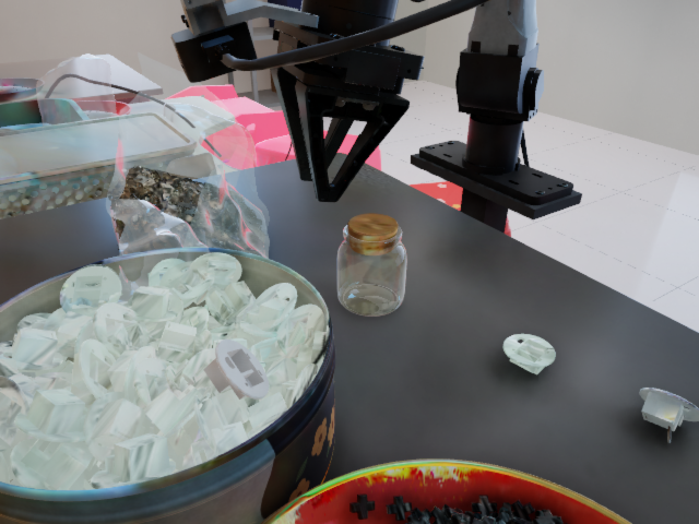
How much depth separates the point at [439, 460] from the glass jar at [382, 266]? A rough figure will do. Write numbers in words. five inches
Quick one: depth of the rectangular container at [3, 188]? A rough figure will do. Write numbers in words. twenty-four inches
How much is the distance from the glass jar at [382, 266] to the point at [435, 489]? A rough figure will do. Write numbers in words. seven inches
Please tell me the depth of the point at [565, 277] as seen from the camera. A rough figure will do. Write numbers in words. eighteen inches
